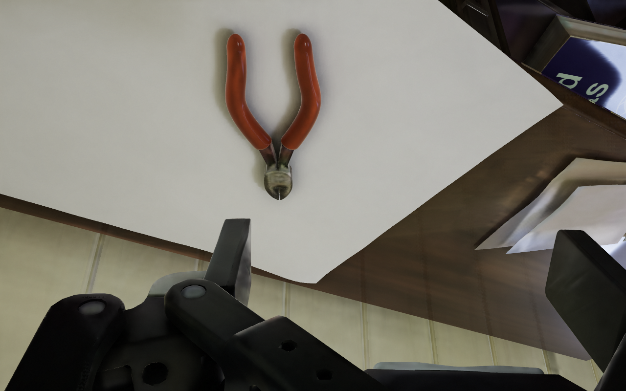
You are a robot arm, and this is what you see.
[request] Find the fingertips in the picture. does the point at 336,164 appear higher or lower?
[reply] higher
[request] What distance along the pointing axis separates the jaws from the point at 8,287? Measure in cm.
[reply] 19.0
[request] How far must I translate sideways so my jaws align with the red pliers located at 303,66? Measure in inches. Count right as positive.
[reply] -1.1
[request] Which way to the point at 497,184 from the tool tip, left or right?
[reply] right
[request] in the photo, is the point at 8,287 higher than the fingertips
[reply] no
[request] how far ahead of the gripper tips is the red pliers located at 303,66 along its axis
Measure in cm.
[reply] 11.8
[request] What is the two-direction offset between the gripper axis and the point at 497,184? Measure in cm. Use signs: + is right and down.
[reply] [9.6, 5.1]
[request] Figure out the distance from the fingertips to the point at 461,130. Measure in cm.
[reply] 16.9
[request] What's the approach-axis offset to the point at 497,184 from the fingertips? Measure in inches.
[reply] 7.4
